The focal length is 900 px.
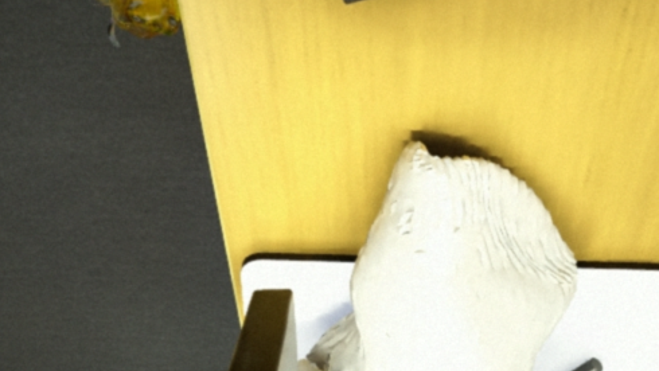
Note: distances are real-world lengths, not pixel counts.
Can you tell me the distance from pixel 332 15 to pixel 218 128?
0.205ft

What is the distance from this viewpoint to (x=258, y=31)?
0.953ft

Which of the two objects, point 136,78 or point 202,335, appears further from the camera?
point 202,335

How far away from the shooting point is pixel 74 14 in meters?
1.165

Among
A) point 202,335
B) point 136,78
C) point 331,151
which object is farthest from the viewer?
point 202,335

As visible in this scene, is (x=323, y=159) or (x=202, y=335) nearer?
(x=323, y=159)

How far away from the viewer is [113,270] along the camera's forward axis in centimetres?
152.8

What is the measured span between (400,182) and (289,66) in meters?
0.055

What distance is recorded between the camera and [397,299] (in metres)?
0.319

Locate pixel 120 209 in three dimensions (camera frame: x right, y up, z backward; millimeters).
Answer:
(-329, -37, -1420)

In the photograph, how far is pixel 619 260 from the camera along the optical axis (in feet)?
1.199

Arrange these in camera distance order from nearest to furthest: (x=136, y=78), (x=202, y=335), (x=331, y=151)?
(x=331, y=151)
(x=136, y=78)
(x=202, y=335)

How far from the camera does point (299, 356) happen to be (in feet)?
1.342

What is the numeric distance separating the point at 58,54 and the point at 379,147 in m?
0.978

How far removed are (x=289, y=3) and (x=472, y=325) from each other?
12.9 centimetres

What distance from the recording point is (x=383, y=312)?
324 millimetres

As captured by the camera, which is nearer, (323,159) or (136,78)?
(323,159)

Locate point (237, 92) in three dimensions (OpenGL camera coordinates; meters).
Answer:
(-0.031, 0.032, -0.308)

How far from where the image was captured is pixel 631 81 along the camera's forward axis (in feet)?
0.990

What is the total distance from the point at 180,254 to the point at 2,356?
489 mm

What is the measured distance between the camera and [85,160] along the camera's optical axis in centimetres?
134.8

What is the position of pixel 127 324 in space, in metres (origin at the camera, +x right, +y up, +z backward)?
(-0.368, -0.253, -1.636)

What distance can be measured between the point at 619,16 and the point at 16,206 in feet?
4.201
